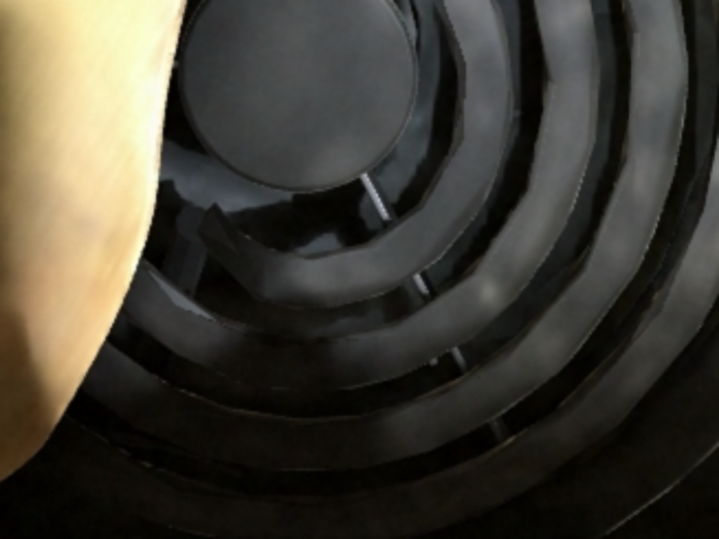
Depth estimate for the surface at column 203, row 12, please.
A: 90 centimetres
B: 47 centimetres
C: 170 centimetres
D: 25 centimetres
D
Camera-to-surface at column 588, row 511 range?
A: 3 centimetres
B: 28 centimetres
C: 6 centimetres
D: 13 centimetres
B
From the camera, how far is the surface at column 396, row 386?
A: 30 centimetres
B: 46 centimetres
C: 70 centimetres
D: 108 centimetres
A
How far away from the viewer does the surface at column 159, row 249 sit?
A: 47 centimetres
B: 30 centimetres
B
Calculate the distance from the surface at column 187, row 419 to the surface at column 64, row 476.
A: 2 centimetres
B: 1 centimetre
A
